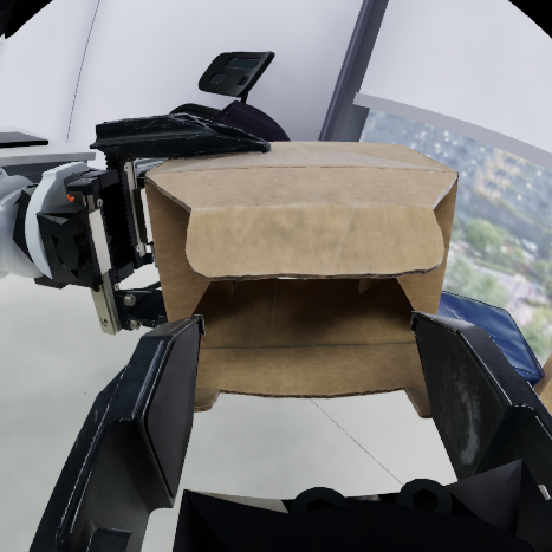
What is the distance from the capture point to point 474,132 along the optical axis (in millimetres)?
772

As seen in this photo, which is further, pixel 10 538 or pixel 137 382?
pixel 10 538

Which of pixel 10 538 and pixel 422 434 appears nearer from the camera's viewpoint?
pixel 10 538

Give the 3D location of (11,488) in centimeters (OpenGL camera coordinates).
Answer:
(-16.0, -12.4, -17.1)

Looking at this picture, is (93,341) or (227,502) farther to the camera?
(93,341)

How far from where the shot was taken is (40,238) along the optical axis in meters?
0.160

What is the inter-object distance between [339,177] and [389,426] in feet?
0.962

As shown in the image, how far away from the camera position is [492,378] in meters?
0.065

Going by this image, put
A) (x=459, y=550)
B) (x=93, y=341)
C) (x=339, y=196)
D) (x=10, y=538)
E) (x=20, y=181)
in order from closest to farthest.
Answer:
(x=459, y=550)
(x=339, y=196)
(x=10, y=538)
(x=20, y=181)
(x=93, y=341)

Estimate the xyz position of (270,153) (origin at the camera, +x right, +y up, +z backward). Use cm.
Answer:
(-0.2, 4.5, -13.9)

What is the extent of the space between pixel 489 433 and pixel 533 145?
0.851m

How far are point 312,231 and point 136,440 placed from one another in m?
0.055

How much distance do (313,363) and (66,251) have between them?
11.5 cm

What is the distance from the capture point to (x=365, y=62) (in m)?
0.984

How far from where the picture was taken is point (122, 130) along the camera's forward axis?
146mm

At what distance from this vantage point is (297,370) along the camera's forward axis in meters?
0.127

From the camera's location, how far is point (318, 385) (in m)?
0.117

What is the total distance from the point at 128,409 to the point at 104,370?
0.269m

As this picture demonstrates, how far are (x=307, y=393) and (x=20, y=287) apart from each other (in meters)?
0.379

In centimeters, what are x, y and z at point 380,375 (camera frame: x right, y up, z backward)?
(3.4, -3.2, -12.2)

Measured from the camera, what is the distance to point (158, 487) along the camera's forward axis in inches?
2.64

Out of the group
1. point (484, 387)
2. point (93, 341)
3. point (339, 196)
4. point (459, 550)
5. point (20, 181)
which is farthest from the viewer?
point (93, 341)

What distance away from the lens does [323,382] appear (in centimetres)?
11.9
